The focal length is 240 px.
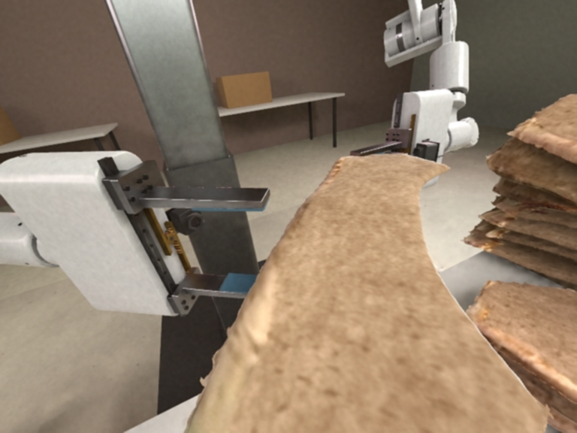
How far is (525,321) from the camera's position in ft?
0.846

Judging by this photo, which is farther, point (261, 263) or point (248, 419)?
point (261, 263)

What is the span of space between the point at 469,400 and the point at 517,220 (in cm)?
37.2

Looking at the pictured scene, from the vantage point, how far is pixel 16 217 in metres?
0.223

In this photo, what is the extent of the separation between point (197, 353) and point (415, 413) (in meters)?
0.824

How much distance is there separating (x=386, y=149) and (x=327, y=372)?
12.67 inches

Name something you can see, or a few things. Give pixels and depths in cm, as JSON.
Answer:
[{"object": "brown ragged sheet", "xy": [509, 221], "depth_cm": 34.7}]

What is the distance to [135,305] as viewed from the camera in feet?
0.739

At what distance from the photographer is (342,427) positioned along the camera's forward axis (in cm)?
8.5

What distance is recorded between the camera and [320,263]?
0.490 ft

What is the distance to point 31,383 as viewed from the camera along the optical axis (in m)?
1.016

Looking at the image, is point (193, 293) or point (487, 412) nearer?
point (487, 412)

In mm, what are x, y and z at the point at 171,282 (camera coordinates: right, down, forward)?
(-107, 60, 218)

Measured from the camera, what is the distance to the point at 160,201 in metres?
0.168

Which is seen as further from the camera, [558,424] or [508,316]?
[508,316]

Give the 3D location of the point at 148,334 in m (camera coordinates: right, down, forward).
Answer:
(-0.679, 0.574, 1.160)

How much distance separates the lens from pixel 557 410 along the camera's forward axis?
21.1 cm

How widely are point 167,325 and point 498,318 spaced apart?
0.926m
